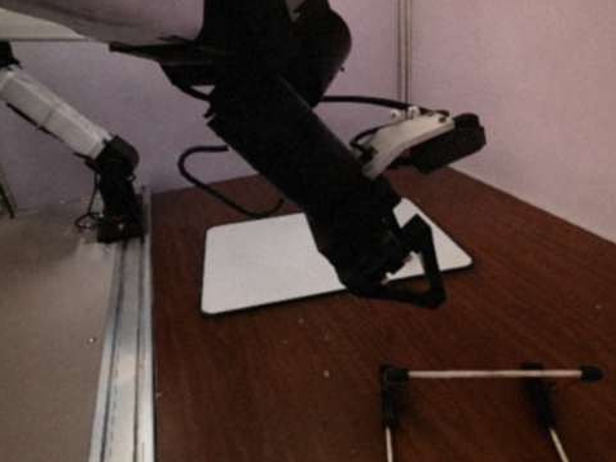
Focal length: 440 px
From the lens, the whiteboard stand at column 535, row 390 is about 40.7 cm away.
From the viewpoint of this photo, the spot at pixel column 51, row 265 is 78.2 cm away.
The spot at pixel column 368, row 177 lies at roughly 29.9 cm from the camera.
In camera coordinates, the spot at pixel column 451, row 269 has a depth of 64.0 cm.
As the crow flies, the spot at pixel column 451, row 269 to the whiteboard stand at column 535, row 390 is 25.1 cm.
The distance separating the spot at pixel column 368, row 177 and the spot at pixel column 304, row 256 is roughly 43.0 cm.
In this image, the depth of the spot at pixel column 61, row 219 is roughly 97.2 cm.
